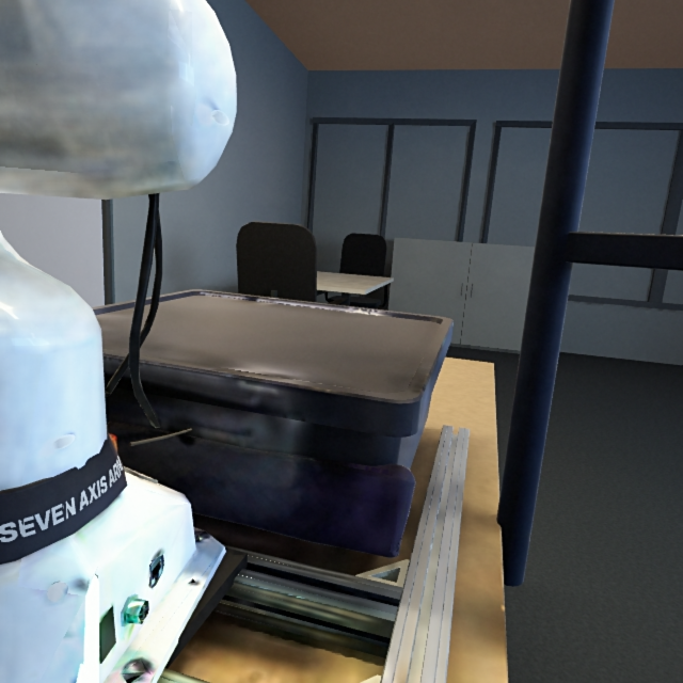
<question>Looking at this photo, what's the depth of the surface at (x=564, y=250)? Report lengths in inches.</question>
<answer>19.2</answer>
<question>Tell which is farther away: the surface at (x=276, y=622) or the surface at (x=30, y=11).</question>
<answer>surface at (x=276, y=622)</answer>
<question>Is the surface at (x=296, y=377) located more distant from the camera compared to the surface at (x=263, y=333)? Return a boolean.</question>
<answer>False</answer>
